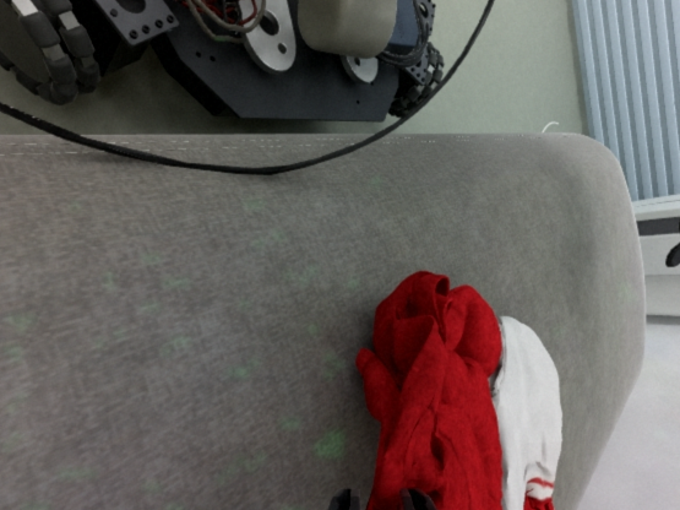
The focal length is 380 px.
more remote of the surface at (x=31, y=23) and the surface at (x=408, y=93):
The surface at (x=408, y=93).
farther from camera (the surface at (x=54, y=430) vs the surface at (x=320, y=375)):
The surface at (x=320, y=375).
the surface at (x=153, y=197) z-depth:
6.8 inches.
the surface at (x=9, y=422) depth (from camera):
4.6 inches.
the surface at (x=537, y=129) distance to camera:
54.9 inches.
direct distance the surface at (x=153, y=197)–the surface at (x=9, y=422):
3.7 inches.
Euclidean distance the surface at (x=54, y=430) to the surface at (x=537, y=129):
63.6 inches.
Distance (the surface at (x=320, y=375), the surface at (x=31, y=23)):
14.9 inches.
